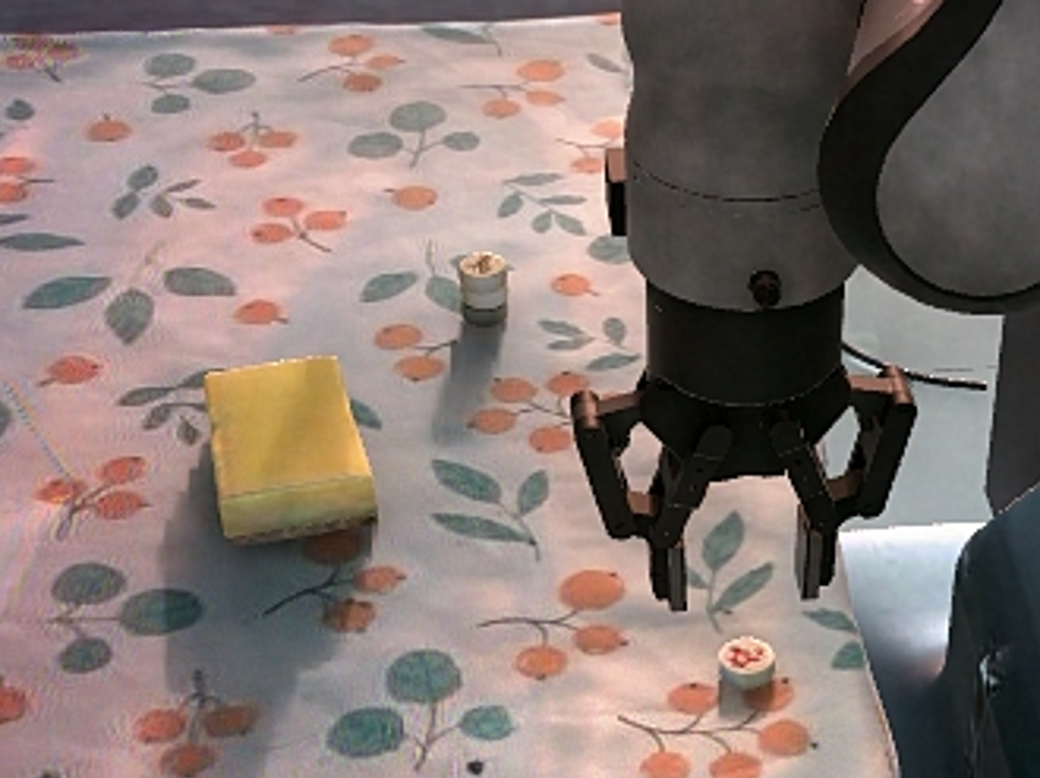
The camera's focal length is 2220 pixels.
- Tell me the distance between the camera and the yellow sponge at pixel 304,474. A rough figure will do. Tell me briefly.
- The yellow sponge at pixel 304,474 sits about 40 inches away.
